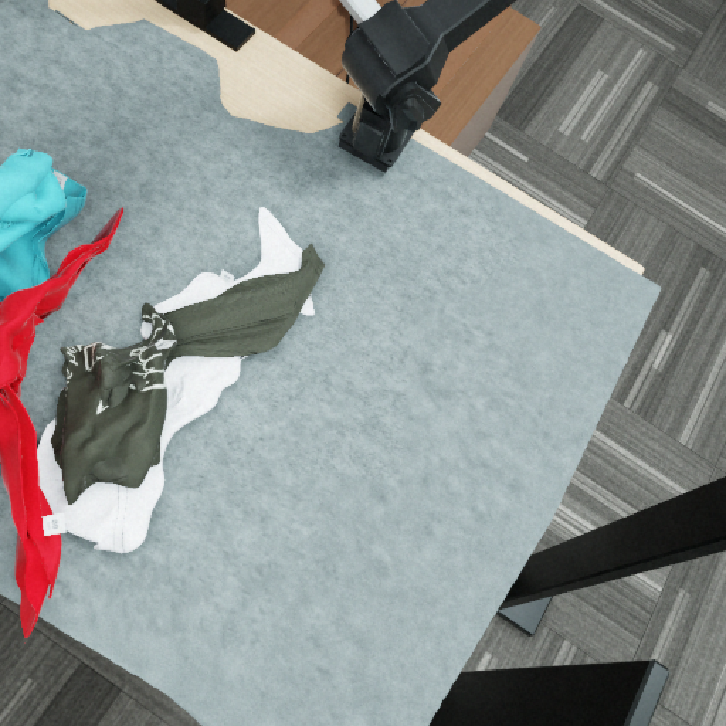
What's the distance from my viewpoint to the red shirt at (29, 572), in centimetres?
56.0
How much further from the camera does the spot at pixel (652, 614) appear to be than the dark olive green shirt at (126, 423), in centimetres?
86.3
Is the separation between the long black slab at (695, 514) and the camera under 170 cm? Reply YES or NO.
YES
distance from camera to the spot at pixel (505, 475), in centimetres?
73.3
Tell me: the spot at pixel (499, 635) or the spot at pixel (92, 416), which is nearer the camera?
spot at pixel (92, 416)
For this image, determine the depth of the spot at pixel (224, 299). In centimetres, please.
72.8
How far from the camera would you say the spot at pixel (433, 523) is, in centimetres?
70.2
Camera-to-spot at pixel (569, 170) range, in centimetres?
189.3
